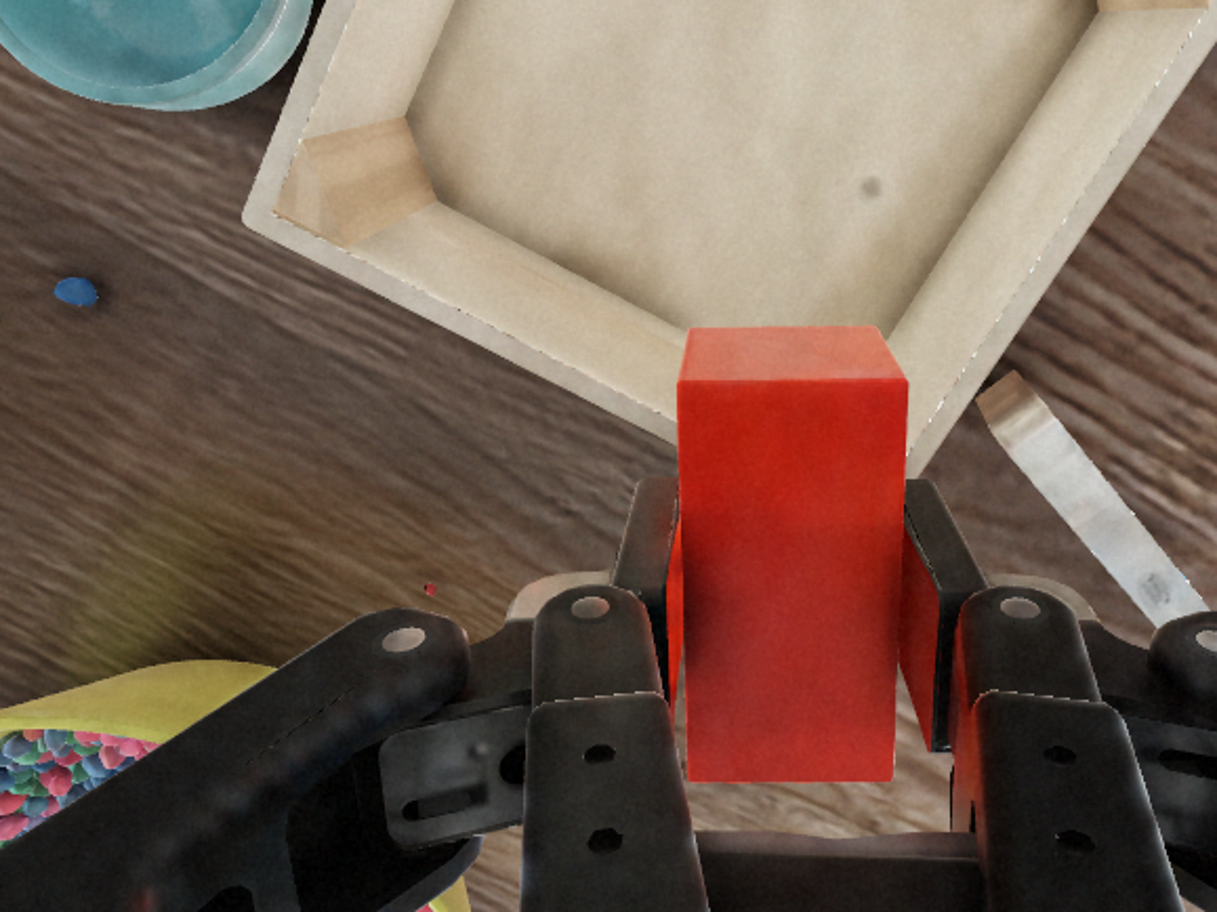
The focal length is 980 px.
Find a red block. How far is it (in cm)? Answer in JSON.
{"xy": [747, 440], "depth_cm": 12.4}
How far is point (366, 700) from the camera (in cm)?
9.0
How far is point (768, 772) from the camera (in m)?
0.138
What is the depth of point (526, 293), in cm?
20.4
